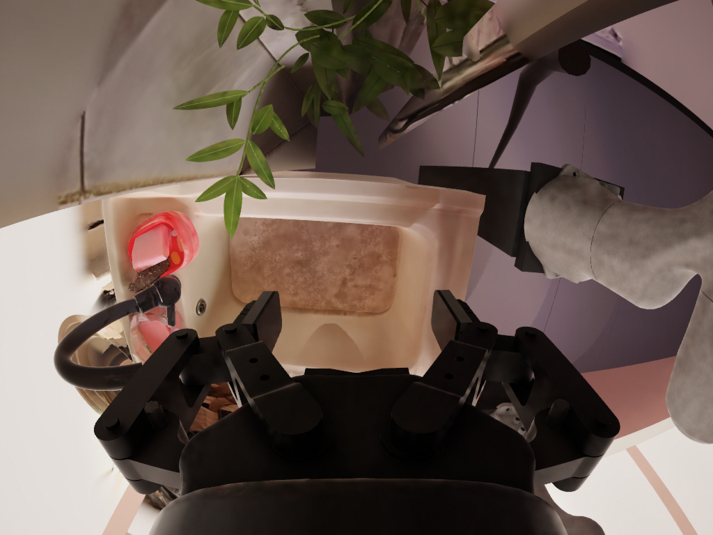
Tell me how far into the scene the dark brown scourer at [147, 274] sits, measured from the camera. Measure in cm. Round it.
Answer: Looks like 39 centimeters.
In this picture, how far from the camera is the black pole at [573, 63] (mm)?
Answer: It's 188 millimeters away.
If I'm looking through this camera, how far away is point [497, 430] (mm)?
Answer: Approximately 61 millimeters.
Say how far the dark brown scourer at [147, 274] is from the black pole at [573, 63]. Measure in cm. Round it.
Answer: Roughly 59 centimeters.
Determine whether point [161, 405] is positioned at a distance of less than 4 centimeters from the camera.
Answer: no
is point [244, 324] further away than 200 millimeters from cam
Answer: no
